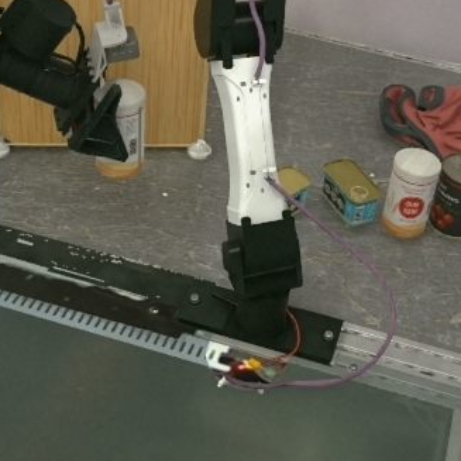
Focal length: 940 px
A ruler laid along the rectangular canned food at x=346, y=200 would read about 0.1 m.
